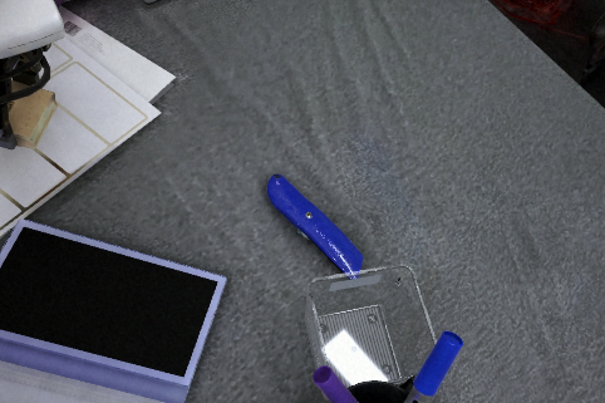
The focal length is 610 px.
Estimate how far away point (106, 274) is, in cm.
54.6
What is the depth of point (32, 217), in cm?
56.1
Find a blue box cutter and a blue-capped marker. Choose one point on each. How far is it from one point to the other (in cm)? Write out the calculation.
Blue box cutter: pixel (305, 215), depth ≈ 62.0 cm
Blue-capped marker: pixel (421, 399), depth ≈ 42.1 cm
Offset in the image plane ≈ 16.3 cm
Depth offset = 62.0 − 42.1 = 19.9 cm
Straight-line distance = √(offset in the image plane² + depth offset²) = √(16.3² + 19.9²) = 25.7 cm
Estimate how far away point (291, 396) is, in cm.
54.8
